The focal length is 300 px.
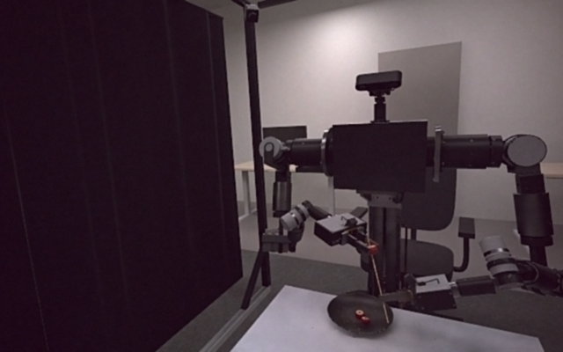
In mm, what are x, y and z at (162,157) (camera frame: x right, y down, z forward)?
(-688, -109, 1751)

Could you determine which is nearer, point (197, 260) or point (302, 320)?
point (302, 320)

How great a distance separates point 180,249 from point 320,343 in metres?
1.234

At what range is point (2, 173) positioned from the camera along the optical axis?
3.363 feet

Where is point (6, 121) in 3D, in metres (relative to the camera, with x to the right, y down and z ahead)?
(-0.953, -0.191, 1.053)

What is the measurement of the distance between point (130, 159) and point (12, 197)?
542 millimetres

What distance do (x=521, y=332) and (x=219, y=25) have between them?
2710 millimetres

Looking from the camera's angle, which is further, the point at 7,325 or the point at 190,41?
the point at 190,41

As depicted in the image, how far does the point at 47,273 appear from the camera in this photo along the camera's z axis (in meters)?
1.207

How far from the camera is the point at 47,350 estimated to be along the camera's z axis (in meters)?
1.139

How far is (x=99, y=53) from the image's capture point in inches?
55.26

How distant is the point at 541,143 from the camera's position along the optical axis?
909 mm

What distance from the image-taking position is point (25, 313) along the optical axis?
107.4cm

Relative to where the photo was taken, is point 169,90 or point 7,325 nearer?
point 7,325

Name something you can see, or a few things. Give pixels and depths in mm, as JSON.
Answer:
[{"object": "black round plate", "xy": [339, 309], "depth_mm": 1026}]

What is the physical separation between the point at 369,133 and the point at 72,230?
127.9cm

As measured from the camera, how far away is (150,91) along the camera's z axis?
1670 millimetres

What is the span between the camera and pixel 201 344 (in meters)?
1.788
